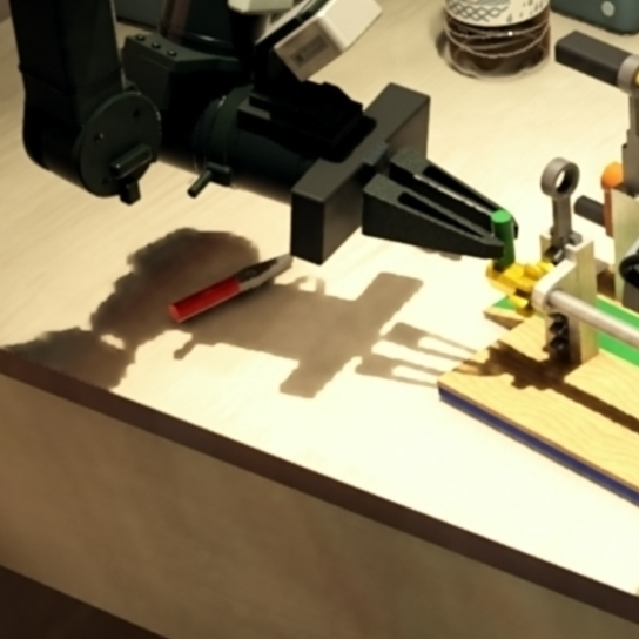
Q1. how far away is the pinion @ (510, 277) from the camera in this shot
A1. 1.53 m.

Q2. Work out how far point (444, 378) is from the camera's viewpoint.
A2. 1.56 m.

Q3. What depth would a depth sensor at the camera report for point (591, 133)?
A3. 1.77 m.

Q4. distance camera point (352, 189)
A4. 1.53 m.

